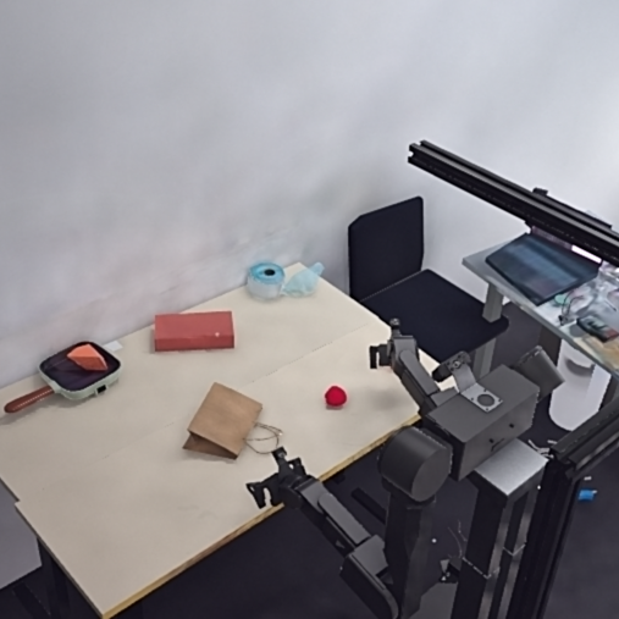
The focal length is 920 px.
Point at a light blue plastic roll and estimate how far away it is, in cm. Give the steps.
Location: (271, 288)
Endpoints: (248, 281), (318, 281)
Span in the image = 318 - 248 = 70 px
Actual span: about 23.1 cm
Distance = focal length * actual span / span in the image = 920 * 23.1 / 70 = 303.6 cm
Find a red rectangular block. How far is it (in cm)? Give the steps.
Location: (206, 324)
Endpoints: (155, 333), (233, 329)
Span in the image = sqrt((233 - 155)^2 + (333 - 329)^2) = 78 px
Actual span: about 22.9 cm
Distance = focal length * actual span / span in the image = 920 * 22.9 / 78 = 270.1 cm
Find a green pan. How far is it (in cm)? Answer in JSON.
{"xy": [77, 376], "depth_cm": 258.2}
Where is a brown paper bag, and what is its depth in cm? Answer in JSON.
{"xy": [236, 418], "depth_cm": 250.4}
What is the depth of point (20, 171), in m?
2.28
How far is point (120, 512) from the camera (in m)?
2.25
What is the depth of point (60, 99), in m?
2.27
